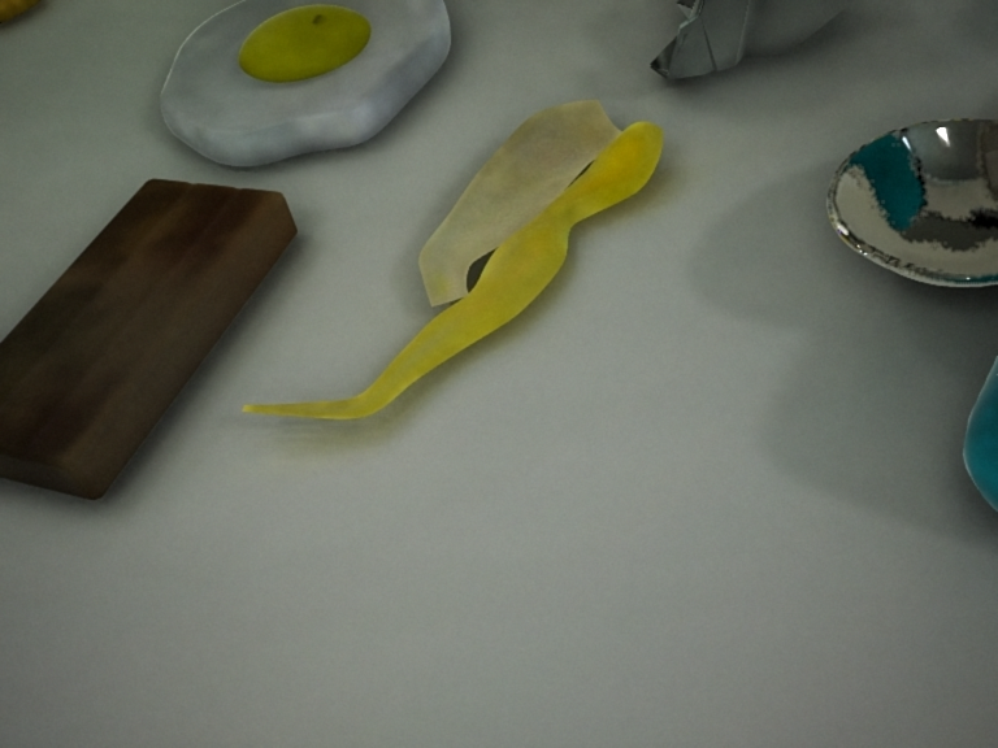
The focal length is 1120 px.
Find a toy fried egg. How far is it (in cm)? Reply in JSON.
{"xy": [263, 107], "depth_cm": 23.6}
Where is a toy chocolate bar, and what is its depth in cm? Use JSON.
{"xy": [139, 335], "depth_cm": 18.7}
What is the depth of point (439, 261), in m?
0.195
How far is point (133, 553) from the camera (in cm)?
16.8
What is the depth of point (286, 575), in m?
0.160
